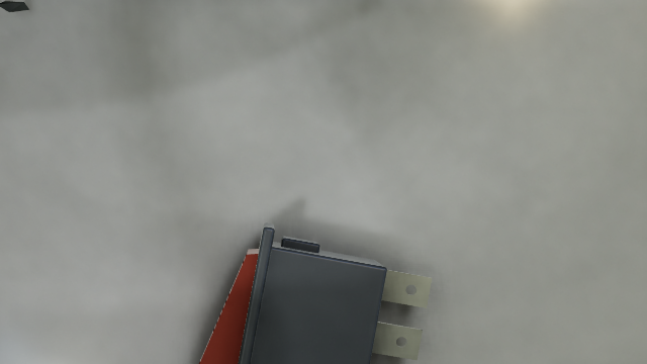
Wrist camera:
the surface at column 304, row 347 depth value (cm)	10.1
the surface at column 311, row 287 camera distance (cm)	10.2
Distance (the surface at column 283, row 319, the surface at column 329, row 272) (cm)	0.9
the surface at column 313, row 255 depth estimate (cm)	10.2
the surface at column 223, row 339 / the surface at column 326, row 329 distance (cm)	1.5
